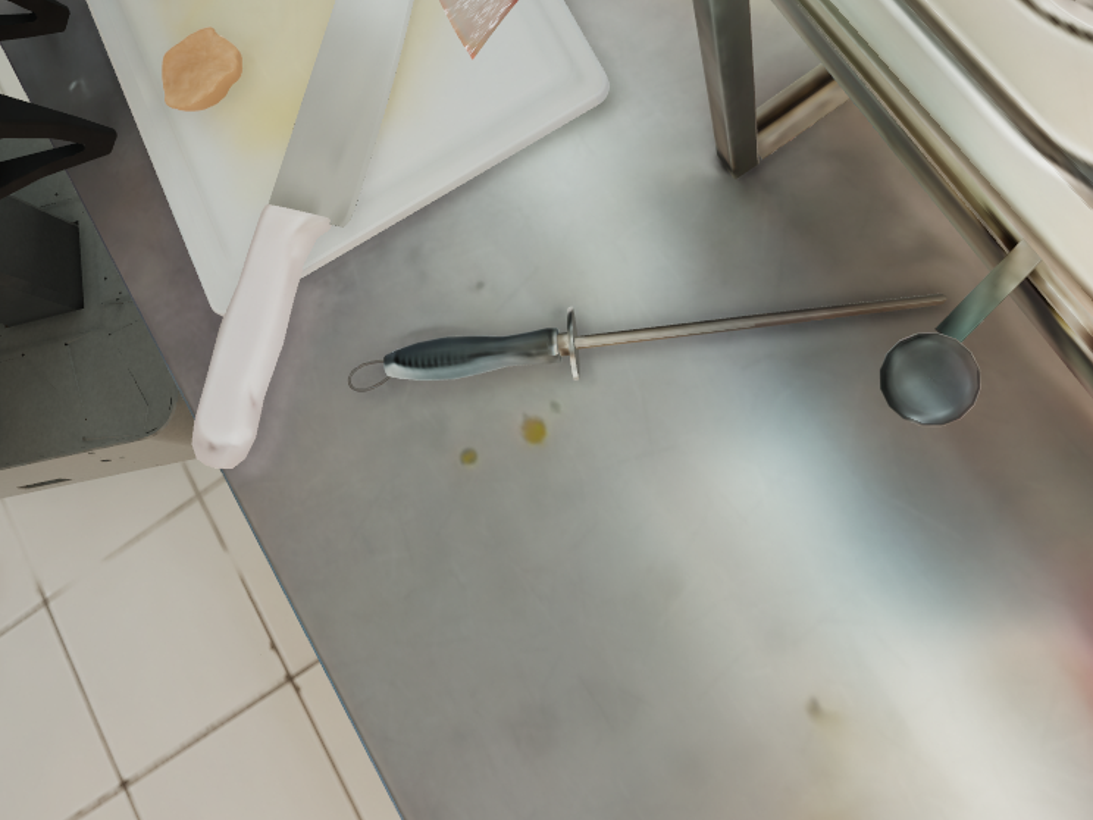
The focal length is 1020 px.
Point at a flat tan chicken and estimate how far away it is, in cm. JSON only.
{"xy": [201, 63], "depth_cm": 57.2}
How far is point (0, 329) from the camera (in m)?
1.35
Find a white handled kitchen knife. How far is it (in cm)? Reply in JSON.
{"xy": [323, 159], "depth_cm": 55.0}
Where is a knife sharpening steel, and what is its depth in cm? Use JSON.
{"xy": [513, 350], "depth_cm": 50.4}
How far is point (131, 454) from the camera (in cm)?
134.8
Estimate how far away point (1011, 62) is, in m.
0.24
